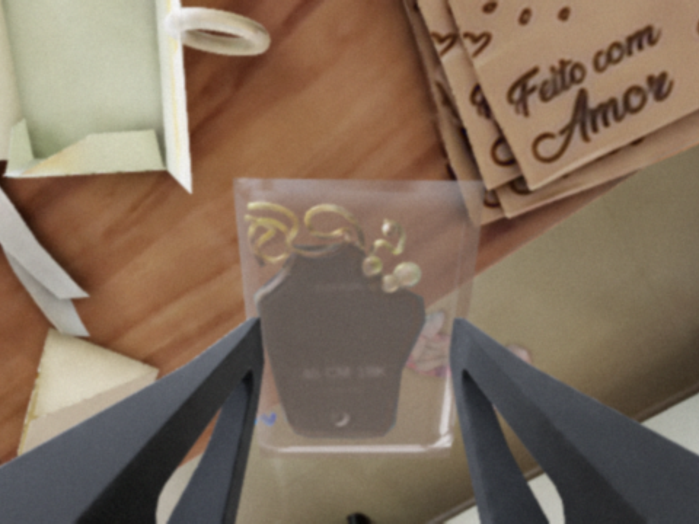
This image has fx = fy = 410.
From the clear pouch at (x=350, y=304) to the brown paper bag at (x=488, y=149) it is 14.4 centimeters.
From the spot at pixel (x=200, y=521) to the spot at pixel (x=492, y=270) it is 120.0 centimeters.
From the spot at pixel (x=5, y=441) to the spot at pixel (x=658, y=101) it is 47.3 centimeters.
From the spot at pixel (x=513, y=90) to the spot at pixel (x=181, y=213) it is 19.4 centimeters.
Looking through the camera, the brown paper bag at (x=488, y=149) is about 21.3 centimeters away.
